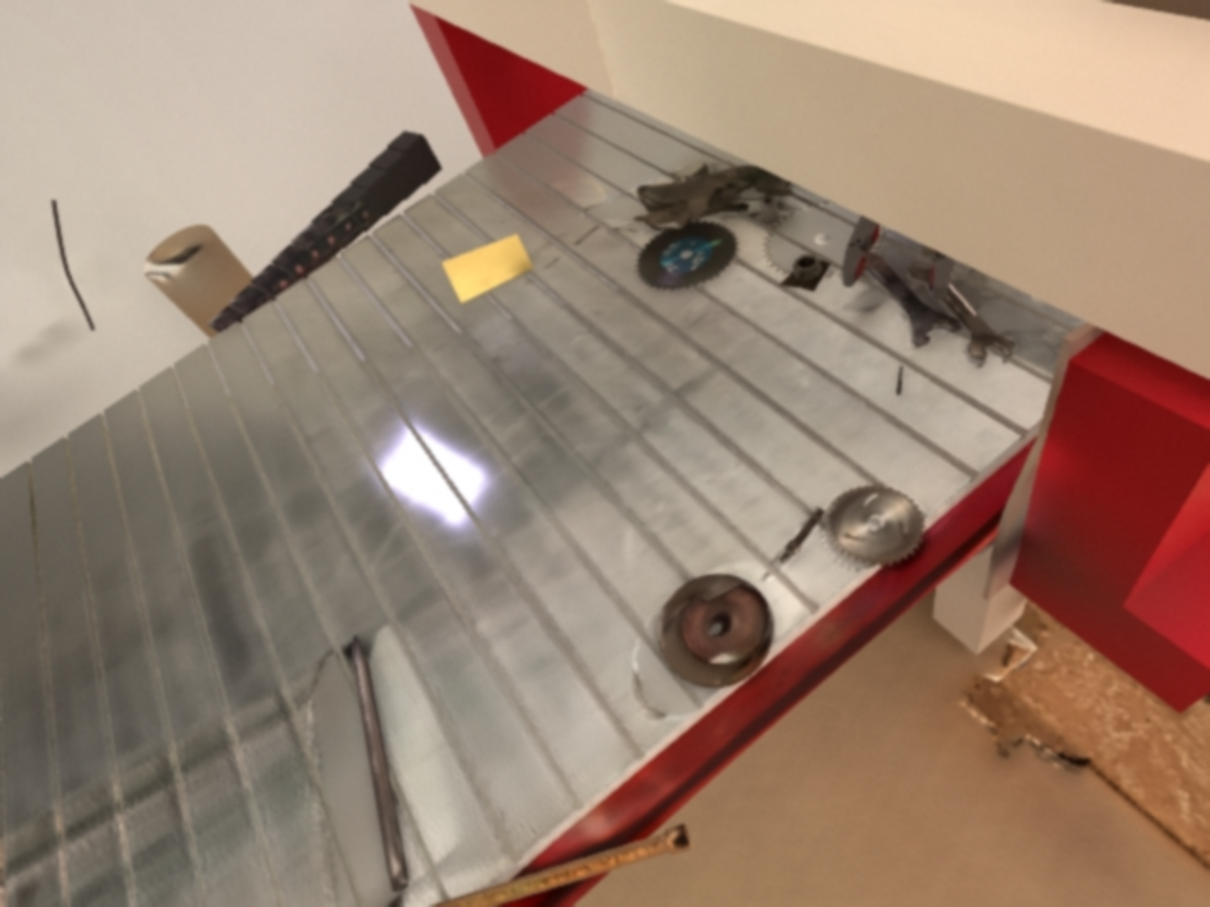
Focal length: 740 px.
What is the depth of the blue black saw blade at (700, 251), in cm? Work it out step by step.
Real size ≈ 18.9 cm
Edge pixels: (637, 275), (736, 238)
Apparent size = √((736 − 637)² + (275 − 238)²) = 106 px
Depth = focal length × real size / apparent size = 740 × 18.9 / 106 = 131.9 cm
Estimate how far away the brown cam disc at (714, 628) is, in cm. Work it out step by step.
Real size ≈ 10.6 cm
Edge pixels: (682, 636), (769, 617)
Apparent size = √((769 − 682)² + (636 − 617)²) = 89 px
Depth = focal length × real size / apparent size = 740 × 10.6 / 89 = 88.1 cm
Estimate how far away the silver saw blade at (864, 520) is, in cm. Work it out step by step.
Real size ≈ 11.4 cm
Edge pixels: (833, 505), (918, 547)
Apparent size = √((918 − 833)² + (547 − 505)²) = 95 px
Depth = focal length × real size / apparent size = 740 × 11.4 / 95 = 88.8 cm
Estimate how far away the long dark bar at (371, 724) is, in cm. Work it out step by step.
Real size ≈ 33.9 cm
Edge pixels: (356, 634), (400, 889)
Apparent size = √((400 − 356)² + (889 − 634)²) = 259 px
Depth = focal length × real size / apparent size = 740 × 33.9 / 259 = 96.9 cm
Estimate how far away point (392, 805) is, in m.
0.893
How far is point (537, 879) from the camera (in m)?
0.791
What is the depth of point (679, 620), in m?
0.921
